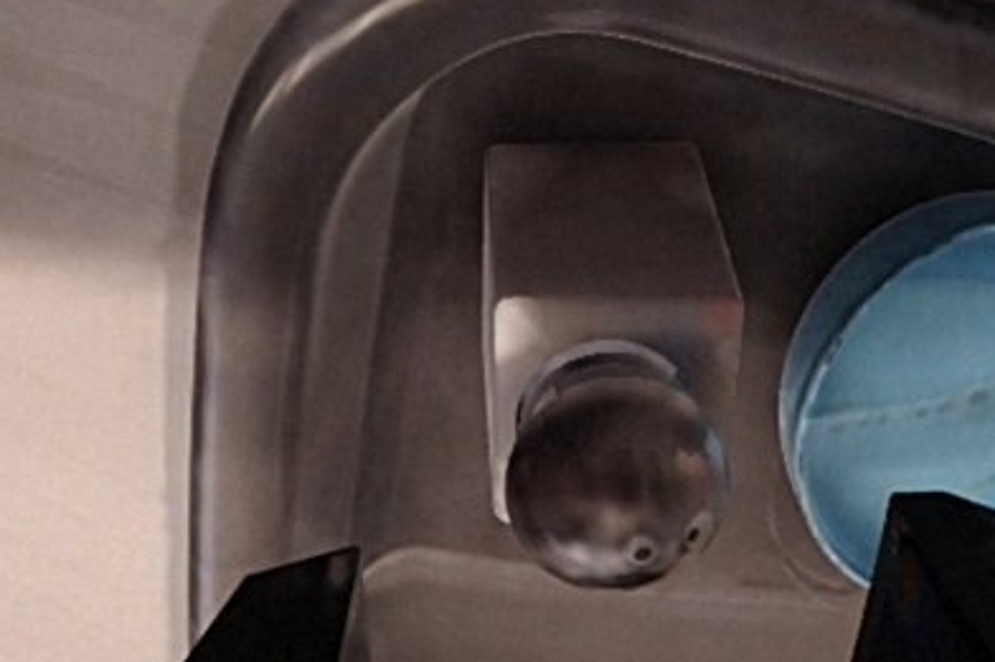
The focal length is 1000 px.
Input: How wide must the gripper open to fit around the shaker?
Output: 3.1 cm.
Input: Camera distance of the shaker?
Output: 10.0 cm.
